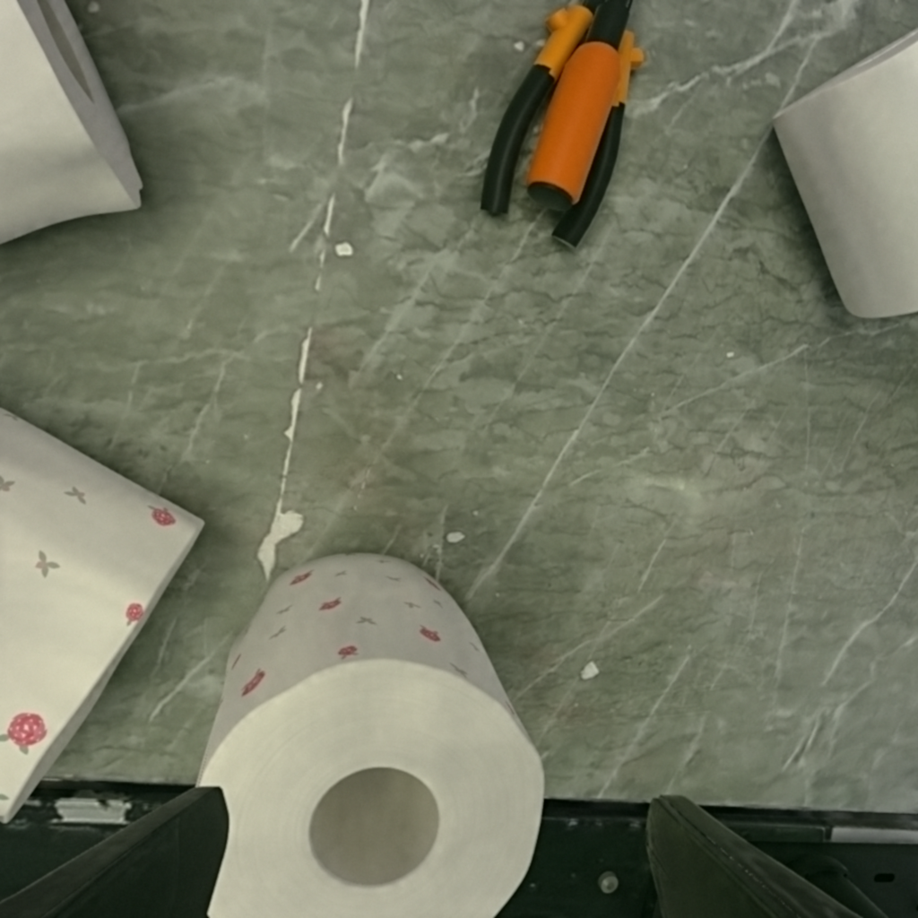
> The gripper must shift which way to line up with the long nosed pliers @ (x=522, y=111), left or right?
right
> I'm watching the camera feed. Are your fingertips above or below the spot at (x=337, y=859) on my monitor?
Above.
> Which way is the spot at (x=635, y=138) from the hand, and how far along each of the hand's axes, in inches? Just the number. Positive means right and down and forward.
(+3.5, -3.0, +10.7)
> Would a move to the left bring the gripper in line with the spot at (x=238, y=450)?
Yes.
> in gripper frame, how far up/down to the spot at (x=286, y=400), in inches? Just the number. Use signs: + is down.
+1.0
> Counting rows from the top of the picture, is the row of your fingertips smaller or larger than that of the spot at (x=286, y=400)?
Larger.
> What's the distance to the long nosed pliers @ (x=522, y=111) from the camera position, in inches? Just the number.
10.6
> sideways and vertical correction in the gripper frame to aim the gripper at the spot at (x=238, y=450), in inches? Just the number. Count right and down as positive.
(-3.7, +1.7)
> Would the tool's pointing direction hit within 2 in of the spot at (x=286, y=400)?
No.
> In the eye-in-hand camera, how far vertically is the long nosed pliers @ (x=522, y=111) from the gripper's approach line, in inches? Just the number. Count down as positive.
-3.4
